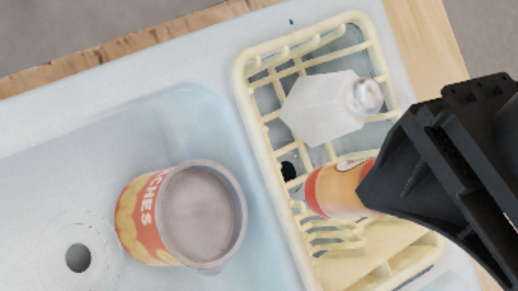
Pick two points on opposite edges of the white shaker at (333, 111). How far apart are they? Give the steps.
Real span: about 4.7 cm
Endpoints: (319, 74), (343, 135)
Span in the image = sqrt((343 - 319)^2 + (135 - 74)^2) = 66 px
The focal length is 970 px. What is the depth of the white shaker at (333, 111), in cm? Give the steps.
Distance from the camera = focal length * real span / span in the image = 970 * 4.7 / 66 = 69.1 cm
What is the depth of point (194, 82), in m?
0.601
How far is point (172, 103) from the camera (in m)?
0.639
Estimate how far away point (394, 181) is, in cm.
51.2
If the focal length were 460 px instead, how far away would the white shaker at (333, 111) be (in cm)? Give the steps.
Distance from the camera = focal length * real span / span in the image = 460 * 4.7 / 66 = 32.8 cm
